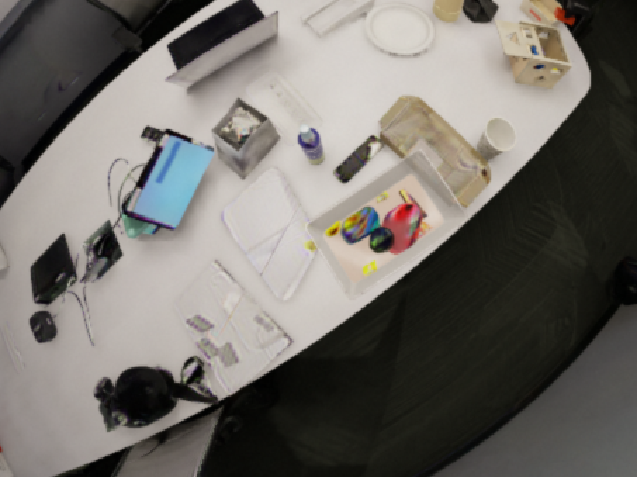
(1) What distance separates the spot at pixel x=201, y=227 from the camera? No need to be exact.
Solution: Roughly 89 cm.
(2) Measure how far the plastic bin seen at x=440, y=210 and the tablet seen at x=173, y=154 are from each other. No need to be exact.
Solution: Roughly 68 cm.
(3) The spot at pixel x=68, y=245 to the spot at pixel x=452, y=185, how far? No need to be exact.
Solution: Roughly 125 cm.
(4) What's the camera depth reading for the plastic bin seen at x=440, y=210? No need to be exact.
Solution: Roughly 80 cm.
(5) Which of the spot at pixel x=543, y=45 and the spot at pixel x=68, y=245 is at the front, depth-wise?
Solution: The spot at pixel x=543, y=45.
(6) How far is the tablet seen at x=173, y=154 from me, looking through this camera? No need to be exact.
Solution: Roughly 75 cm.
